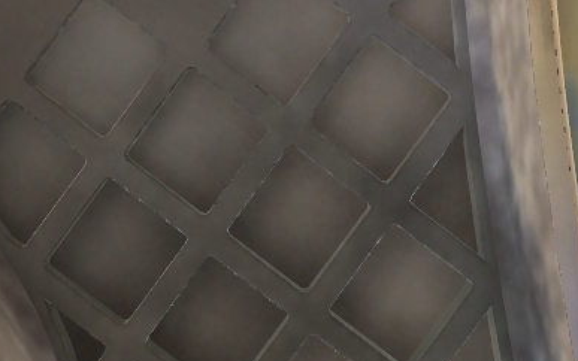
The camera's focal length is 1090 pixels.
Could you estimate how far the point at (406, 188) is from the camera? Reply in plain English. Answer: It's roughly 12.4 centimeters from the lens.
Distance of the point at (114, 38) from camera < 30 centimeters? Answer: Yes
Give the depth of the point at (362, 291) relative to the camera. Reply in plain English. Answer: 12.7 centimeters.
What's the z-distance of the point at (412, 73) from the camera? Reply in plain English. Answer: 12.6 centimeters, roughly.
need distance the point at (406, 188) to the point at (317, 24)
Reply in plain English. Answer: Close to 2.2 centimeters.
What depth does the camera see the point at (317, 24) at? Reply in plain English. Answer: That's 12.6 centimeters.
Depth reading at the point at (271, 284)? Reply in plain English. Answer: About 12.4 centimeters.
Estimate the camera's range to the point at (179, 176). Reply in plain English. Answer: I'd say 12.7 centimeters.
